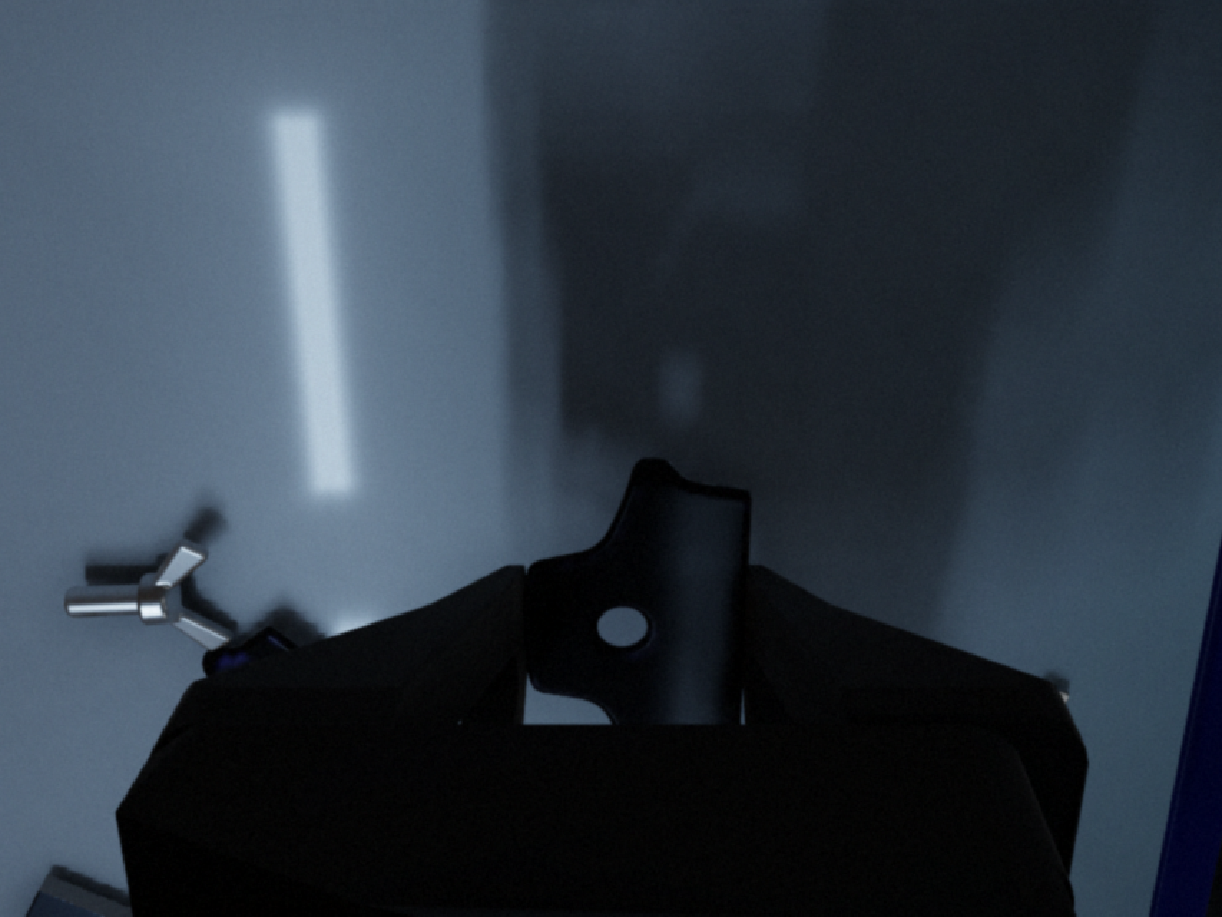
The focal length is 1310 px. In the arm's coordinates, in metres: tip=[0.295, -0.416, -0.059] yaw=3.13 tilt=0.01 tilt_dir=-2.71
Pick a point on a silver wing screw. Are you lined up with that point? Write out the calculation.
Silver wing screw: at (158, 606)
Where the gripper would land: (635, 522)
Offset right in the picture ≈ -0.075 m
Offset up in the picture ≈ -0.010 m
Picture right, in the arm's axes = (cos(yaw), sin(yaw)) = (cos(3.13), sin(3.13)) = (-1.000, 0.012)
Picture up, in the arm's axes = (-sin(yaw), cos(yaw)) = (-0.012, -1.000)
Move = offset right × picture right + offset up × picture up = -0.075 × (-1.000, 0.012) + (-0.010) × (-0.012, -1.000) = (0.075, 0.009) m
New position = tip + move = (0.295, -0.416) + (0.075, 0.009) = (0.370, -0.407) m
Distance to move = √(0.075² + 0.009²) = 0.076 m
Lined up (within 0.02 m)? 0.076 ≥ 0.02, so no
